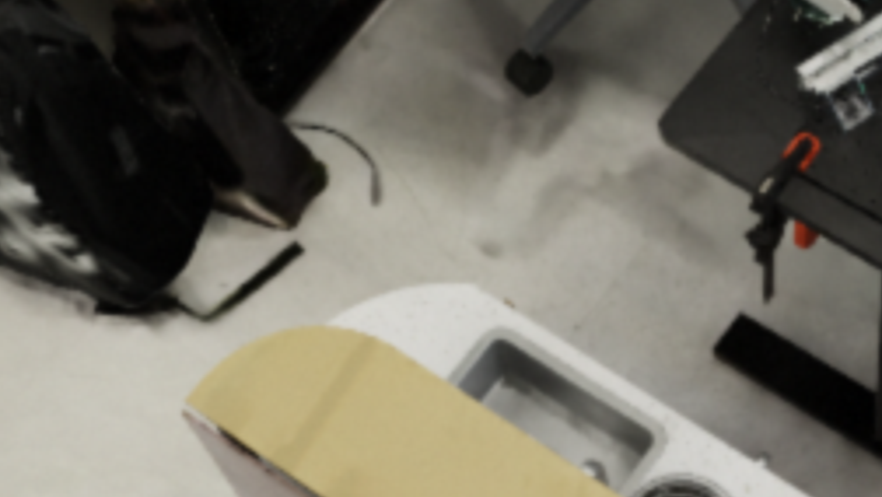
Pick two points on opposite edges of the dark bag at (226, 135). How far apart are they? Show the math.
Actual size ≈ 35.5 cm
Endpoints: (112, 54), (314, 197)
Size in pixels = √((314 - 112)² + (197 - 54)²) = 247 px
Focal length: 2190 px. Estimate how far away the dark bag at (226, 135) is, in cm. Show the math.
Depth = focal length · actual size / size in pixels = 2190 · 35.5 / 247 = 314.8 cm
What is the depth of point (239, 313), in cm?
316.9
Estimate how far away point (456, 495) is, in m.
1.953
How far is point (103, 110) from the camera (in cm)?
296.3
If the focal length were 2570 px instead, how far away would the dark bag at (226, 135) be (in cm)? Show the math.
Depth = focal length · actual size / size in pixels = 2570 · 35.5 / 247 = 369.4 cm
